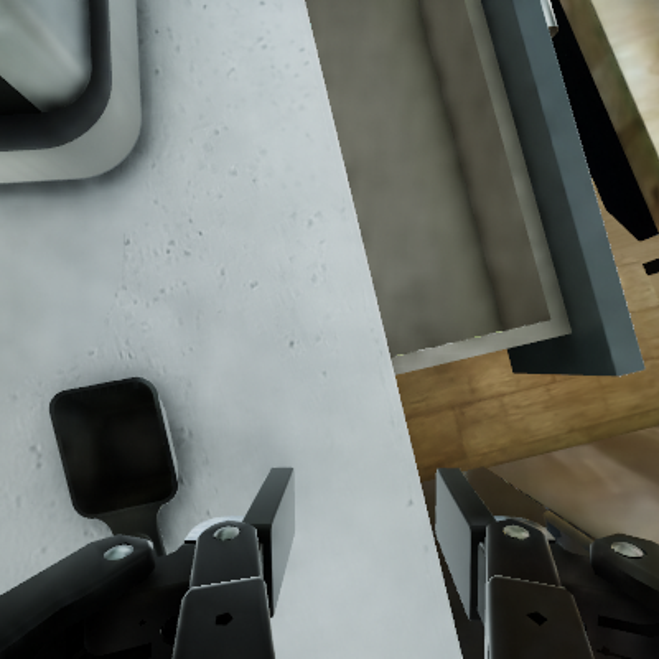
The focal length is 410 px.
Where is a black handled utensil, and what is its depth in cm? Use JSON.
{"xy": [122, 493], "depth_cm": 17.9}
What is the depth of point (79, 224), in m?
0.20
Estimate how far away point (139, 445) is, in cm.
18.8
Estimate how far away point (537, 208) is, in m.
0.29
